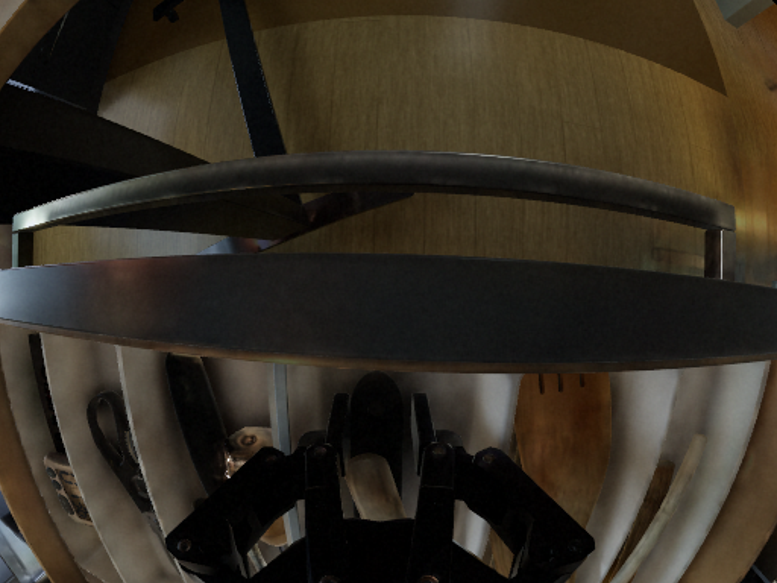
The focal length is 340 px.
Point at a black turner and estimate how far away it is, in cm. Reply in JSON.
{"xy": [374, 436], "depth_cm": 16.2}
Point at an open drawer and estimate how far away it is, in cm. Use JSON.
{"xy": [534, 319], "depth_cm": 5.8}
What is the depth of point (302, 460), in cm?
12.3
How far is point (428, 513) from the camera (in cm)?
9.1
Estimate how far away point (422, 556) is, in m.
0.08
